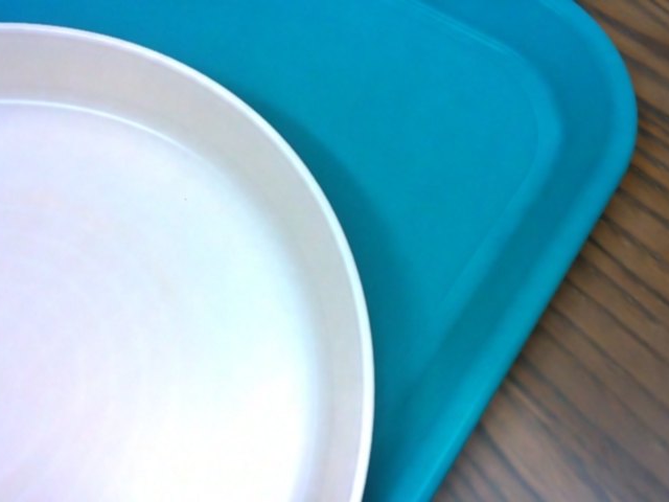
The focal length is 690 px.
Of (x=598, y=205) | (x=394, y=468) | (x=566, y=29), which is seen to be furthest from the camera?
(x=566, y=29)

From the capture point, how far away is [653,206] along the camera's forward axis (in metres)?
0.185

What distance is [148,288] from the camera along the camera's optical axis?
0.165m

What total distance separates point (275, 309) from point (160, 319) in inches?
1.06

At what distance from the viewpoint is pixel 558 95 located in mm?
194

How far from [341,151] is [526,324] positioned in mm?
70

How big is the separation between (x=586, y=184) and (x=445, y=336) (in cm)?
5.1

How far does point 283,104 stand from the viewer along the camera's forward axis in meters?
0.194

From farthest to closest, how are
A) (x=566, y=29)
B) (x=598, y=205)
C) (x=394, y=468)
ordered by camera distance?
(x=566, y=29) > (x=598, y=205) > (x=394, y=468)

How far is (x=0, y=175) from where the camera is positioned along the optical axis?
0.178 metres

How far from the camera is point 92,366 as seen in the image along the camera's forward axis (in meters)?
0.156

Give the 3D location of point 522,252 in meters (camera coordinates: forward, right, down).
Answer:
(0.165, 0.045, 0.000)

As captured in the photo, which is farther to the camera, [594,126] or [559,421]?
[594,126]

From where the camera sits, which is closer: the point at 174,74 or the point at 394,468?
the point at 394,468

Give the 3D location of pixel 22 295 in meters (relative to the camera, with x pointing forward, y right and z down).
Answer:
(0.163, -0.074, 0.011)

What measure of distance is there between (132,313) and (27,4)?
0.365 feet

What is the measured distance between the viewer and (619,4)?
0.717 ft

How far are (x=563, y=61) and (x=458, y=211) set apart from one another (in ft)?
0.182

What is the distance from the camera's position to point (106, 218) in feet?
0.567

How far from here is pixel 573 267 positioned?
0.177m

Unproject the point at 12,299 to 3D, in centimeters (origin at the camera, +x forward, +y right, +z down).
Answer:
(16.3, -7.6, 1.1)

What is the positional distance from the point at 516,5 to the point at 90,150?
0.126 m

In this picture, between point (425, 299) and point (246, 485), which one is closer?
point (246, 485)
